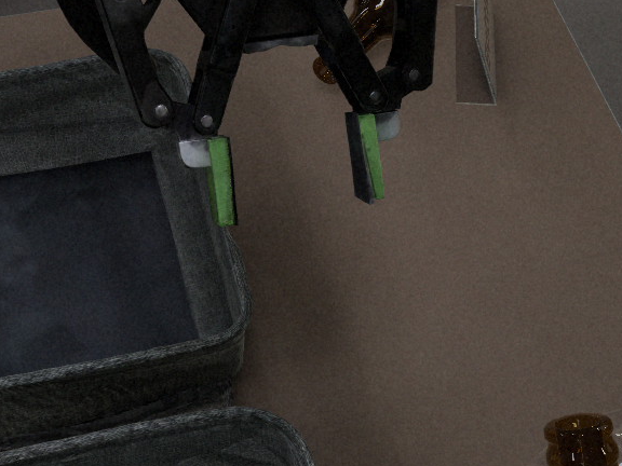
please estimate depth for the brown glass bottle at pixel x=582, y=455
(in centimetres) 46.7
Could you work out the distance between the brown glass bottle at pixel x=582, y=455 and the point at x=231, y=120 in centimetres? 63.9
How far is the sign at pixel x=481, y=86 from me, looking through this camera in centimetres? 108.2
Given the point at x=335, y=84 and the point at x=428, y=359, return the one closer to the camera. point at x=428, y=359
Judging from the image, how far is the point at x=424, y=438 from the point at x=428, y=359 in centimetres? 6.4
